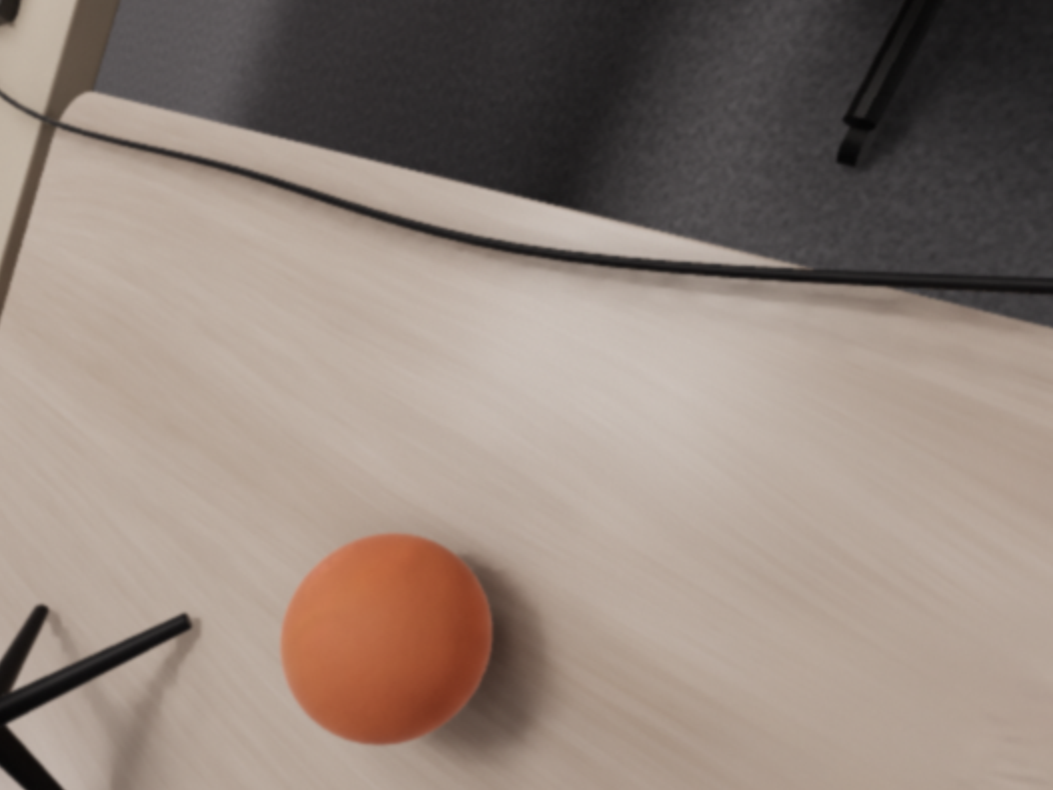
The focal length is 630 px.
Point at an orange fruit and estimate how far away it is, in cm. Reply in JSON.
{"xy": [358, 663], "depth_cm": 18.6}
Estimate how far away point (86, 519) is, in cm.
39.1
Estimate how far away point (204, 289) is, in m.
0.35
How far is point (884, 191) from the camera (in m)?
0.81
